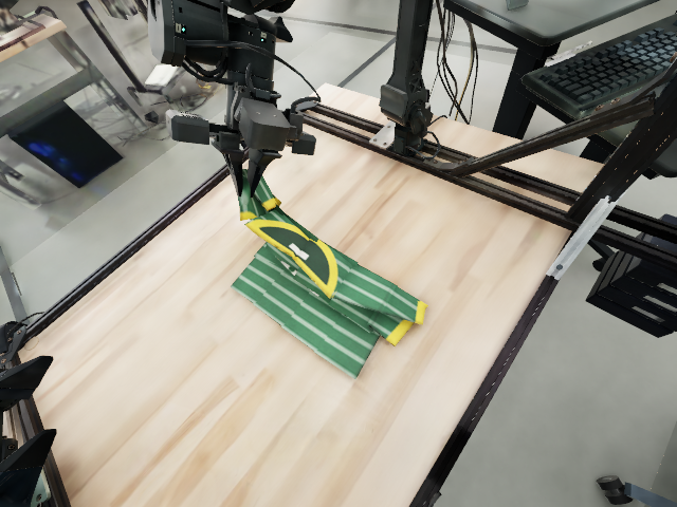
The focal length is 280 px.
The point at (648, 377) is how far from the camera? The photo places the point at (648, 377) at a depth of 105.9 cm.
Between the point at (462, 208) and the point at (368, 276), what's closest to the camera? Looking at the point at (462, 208) and the point at (368, 276), what sits nearer the lens is the point at (368, 276).
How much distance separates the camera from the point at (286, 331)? From where the picture was taken, the point at (286, 331) is about 49.9 cm away.
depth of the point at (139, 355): The z-distance from the camera to the point at (139, 355) is 53.0 cm.
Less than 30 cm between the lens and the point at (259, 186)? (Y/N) N.
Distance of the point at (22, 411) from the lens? From where the picture was taken, the point at (22, 411) is about 49.4 cm away.
